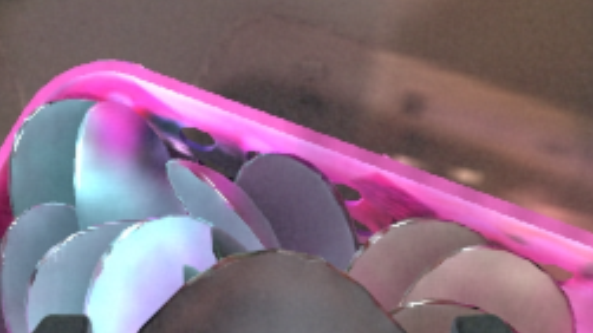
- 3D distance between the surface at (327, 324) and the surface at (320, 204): 6 inches
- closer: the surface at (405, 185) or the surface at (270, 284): the surface at (270, 284)
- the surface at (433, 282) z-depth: 9 inches
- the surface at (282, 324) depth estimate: 5 inches
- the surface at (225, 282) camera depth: 4 inches
